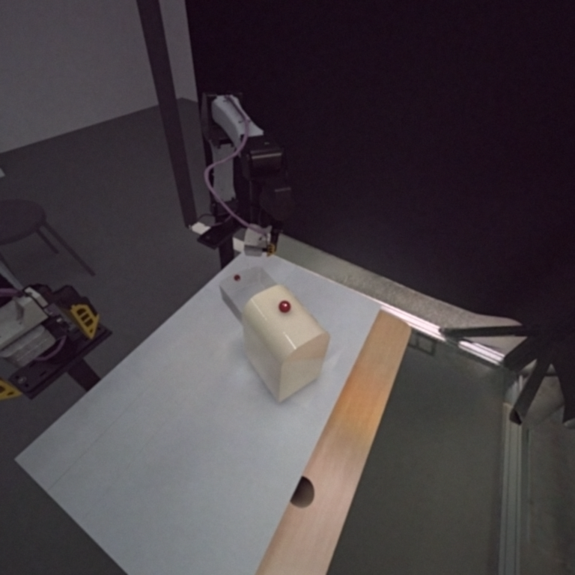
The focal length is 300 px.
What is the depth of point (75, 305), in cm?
39.1
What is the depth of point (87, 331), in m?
0.419
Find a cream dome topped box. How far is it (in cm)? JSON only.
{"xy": [252, 294], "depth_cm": 77.1}
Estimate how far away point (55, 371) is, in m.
0.687
